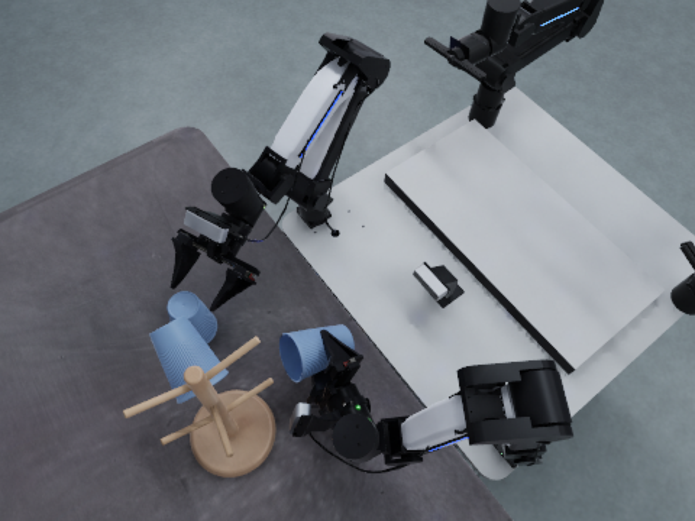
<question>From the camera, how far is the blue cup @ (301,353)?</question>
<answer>About 85.2 cm.</answer>
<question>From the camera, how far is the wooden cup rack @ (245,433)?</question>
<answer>About 94.3 cm.</answer>
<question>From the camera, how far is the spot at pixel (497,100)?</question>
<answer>About 123.9 cm.</answer>
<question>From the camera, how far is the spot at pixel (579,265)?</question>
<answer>About 110.8 cm.</answer>
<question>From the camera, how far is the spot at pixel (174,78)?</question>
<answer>About 239.0 cm.</answer>
